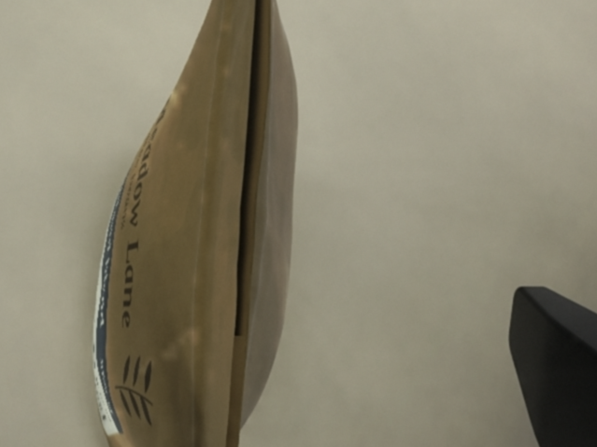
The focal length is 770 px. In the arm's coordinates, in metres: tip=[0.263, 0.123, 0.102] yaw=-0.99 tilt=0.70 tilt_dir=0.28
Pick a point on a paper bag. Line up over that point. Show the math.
Paper bag: pixel (166, 235)
Spot straight below the gripper: (207, 326)
Error right in the picture ≈ -0.004 m
Error up in the picture ≈ 0.022 m
Picture right, in the arm's axes = (cos(yaw), sin(yaw)) = (cos(-0.99), sin(-0.99)) = (0.549, -0.836)
Picture up, in the arm's axes = (-sin(yaw), cos(yaw)) = (0.836, 0.549)
Move = error right × picture right + error up × picture up = -0.004 × (0.549, -0.836) + 0.022 × (0.836, 0.549) = (0.016, 0.015) m
Goal = tip + move = (0.263, 0.123) + (0.016, 0.015) = (0.279, 0.138) m
Length of the move = √(0.016² + 0.015²) = 0.022 m
Lined up before the move (within 0.02 m)? 0.022 ≥ 0.02, so no
